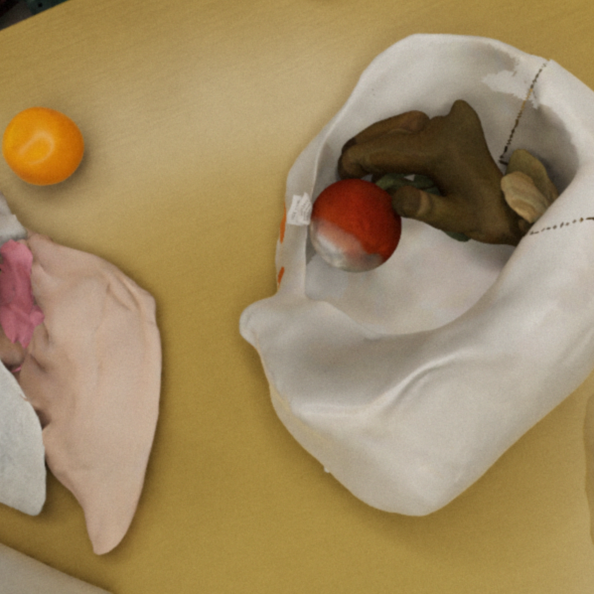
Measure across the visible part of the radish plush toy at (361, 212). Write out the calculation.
Physical size ≈ 7.7 cm
Edge pixels: (357, 179), (369, 270)
Apparent size = √((369 - 357)² + (270 - 179)²) = 92 px
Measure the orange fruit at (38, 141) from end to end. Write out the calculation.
Physical size ≈ 7.3 cm
Edge pixels: (14, 117), (71, 174)
Apparent size = √((71 - 14)² + (174 - 117)²) = 81 px
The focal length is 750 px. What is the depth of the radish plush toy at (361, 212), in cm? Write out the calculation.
Distance = focal length · physical size / apparent size = 750 · 7.7 / 92 = 62.8 cm
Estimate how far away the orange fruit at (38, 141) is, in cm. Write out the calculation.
Distance = focal length · physical size / apparent size = 750 · 7.3 / 81 = 67.6 cm
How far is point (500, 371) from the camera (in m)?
0.532
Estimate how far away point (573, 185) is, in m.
0.568
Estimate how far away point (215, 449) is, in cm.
69.2
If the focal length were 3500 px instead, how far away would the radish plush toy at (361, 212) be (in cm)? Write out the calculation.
Distance = focal length · physical size / apparent size = 3500 · 7.7 / 92 = 292.9 cm
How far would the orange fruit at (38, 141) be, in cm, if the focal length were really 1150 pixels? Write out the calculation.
Distance = focal length · physical size / apparent size = 1150 · 7.3 / 81 = 103.6 cm
